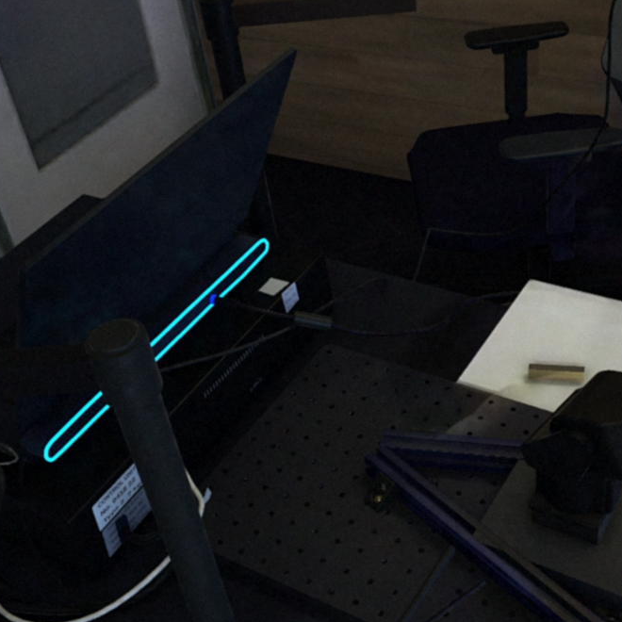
what depth is the spot at pixel (122, 611) at
(Unit: meters) Reply in plain English.
Close to 0.926 m.
I'd like the distance from the camera to the spot at pixel (164, 181). (Unit: meters) Reply in plain English.
0.873 m or so.
Between the spot at pixel (75, 528) and the spot at pixel (237, 411), how much farther out is the latter, in meters? Reply in plain English.
Around 0.183 m deeper.
Can you tell how far the spot at pixel (435, 289) is from the camera, in meters? Reply in plain English.
The spot at pixel (435, 289) sits about 1.230 m away.
